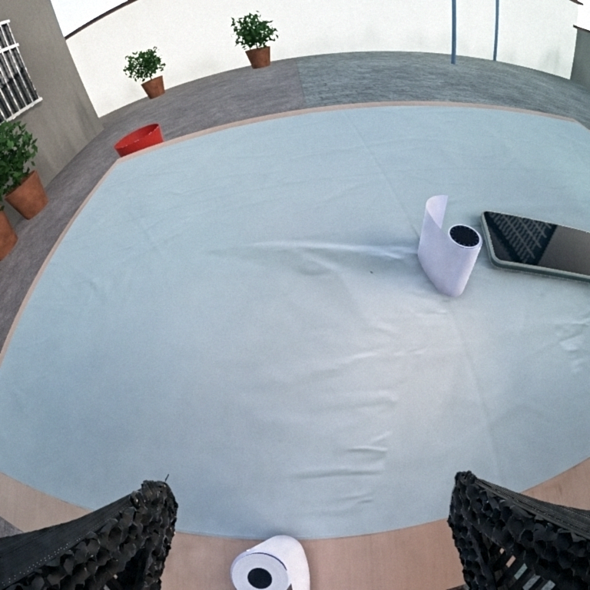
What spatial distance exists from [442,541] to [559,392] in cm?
14.1

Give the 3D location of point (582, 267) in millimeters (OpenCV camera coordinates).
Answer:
(292, -28, 207)

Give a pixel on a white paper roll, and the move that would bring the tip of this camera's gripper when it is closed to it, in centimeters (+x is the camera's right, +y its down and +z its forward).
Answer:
(459, 252), offset (11.2, -9.1, 12.1)

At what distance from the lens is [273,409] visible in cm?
19.9

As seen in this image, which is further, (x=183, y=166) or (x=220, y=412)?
(x=183, y=166)

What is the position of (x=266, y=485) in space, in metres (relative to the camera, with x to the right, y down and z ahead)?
(-0.018, 0.122, 0.167)

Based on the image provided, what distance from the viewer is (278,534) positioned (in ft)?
0.479

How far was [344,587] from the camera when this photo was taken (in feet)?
0.388

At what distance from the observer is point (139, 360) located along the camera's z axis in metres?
0.240

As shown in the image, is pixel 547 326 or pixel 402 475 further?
pixel 547 326

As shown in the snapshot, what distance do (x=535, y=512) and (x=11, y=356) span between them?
1.600 feet

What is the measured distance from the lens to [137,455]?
18.7 centimetres

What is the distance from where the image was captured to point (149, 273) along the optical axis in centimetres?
30.8

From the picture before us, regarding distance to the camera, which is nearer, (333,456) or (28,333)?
(333,456)

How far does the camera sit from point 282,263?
283mm

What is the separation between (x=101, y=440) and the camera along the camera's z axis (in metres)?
0.196

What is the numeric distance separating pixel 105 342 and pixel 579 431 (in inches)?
16.68

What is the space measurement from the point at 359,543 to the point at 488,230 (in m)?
0.288

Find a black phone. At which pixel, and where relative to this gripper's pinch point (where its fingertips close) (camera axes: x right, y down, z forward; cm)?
(520,238), offset (22.2, -11.8, 17.0)
